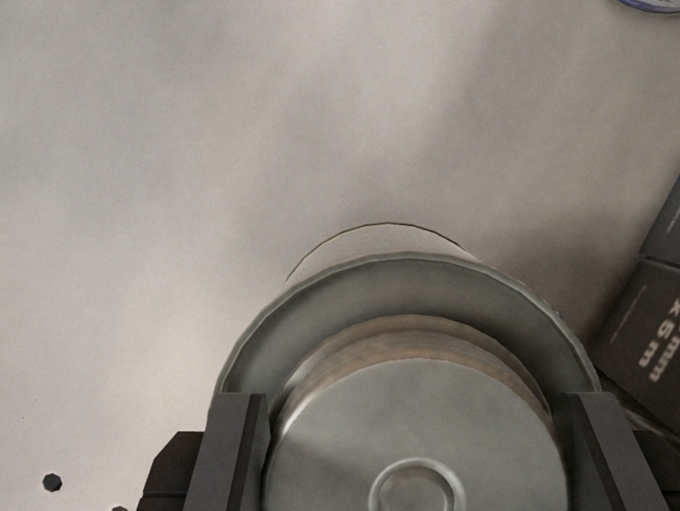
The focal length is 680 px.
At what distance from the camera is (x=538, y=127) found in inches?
8.48

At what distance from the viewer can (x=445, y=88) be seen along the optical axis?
0.215m

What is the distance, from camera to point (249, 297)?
0.225 metres

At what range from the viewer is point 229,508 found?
79mm

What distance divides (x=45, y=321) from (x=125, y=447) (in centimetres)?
5.1

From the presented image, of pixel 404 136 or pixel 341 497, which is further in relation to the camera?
pixel 404 136

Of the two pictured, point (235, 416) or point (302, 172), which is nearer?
point (235, 416)

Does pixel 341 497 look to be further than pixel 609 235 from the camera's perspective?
No

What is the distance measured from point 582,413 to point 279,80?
0.156m

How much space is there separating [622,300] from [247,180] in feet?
0.418

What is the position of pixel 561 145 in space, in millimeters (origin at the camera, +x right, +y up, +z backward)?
(71, 35, -216)

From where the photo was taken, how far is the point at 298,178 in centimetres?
22.0

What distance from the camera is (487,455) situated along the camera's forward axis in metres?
0.090

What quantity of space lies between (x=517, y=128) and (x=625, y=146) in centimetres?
3.6

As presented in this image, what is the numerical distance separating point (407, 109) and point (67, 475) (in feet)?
0.554

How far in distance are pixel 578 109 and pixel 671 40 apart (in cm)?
3.6

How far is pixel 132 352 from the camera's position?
22.9 centimetres

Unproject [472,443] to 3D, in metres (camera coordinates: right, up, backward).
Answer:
(0.018, -0.025, -0.090)

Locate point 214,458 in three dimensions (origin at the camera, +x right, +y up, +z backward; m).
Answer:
(-0.016, -0.025, -0.085)

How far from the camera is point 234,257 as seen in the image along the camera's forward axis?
224 millimetres

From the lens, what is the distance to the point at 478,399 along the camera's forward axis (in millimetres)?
89
